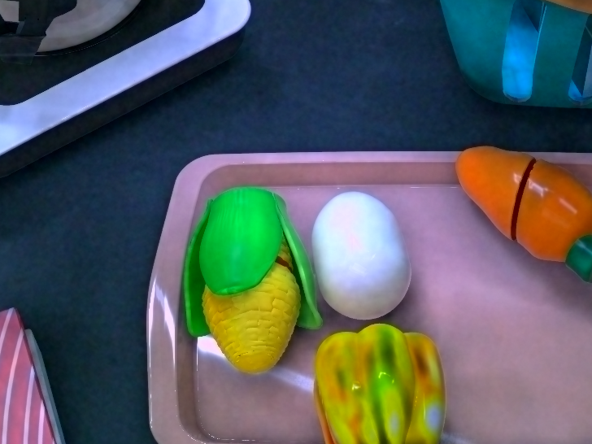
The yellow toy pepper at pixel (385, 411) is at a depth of 451 millimeters.
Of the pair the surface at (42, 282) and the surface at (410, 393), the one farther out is the surface at (42, 282).
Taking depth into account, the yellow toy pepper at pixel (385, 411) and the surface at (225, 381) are 90 millimeters apart.
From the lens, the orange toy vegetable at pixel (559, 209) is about 516 millimeters away.
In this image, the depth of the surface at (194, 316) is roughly 521 millimeters.
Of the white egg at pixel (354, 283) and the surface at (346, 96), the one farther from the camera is the surface at (346, 96).
